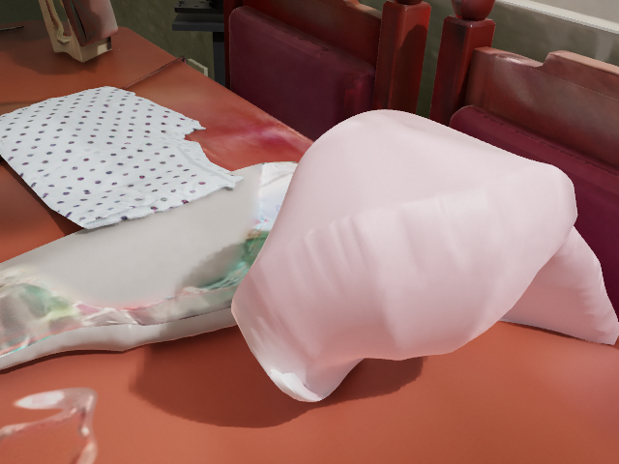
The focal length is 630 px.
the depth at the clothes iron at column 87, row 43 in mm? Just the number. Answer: 1046
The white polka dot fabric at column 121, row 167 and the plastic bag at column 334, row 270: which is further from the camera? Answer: white polka dot fabric
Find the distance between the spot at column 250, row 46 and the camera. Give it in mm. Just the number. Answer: 944
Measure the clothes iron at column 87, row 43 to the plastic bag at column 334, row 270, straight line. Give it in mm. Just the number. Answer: 867
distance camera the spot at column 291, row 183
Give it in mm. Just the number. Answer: 391
